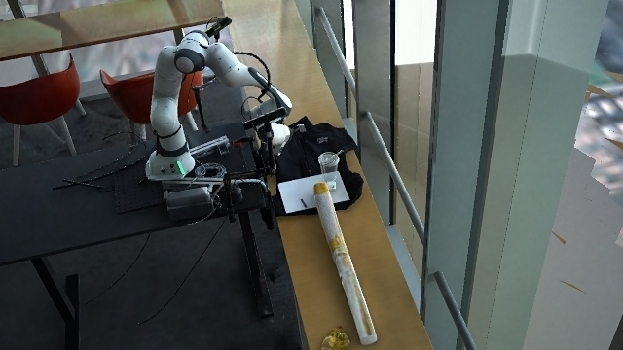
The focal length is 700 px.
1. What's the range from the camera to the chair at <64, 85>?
4.25 metres
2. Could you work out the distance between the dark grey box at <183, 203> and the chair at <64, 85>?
1.67 metres
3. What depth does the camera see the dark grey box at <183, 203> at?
3.04 metres
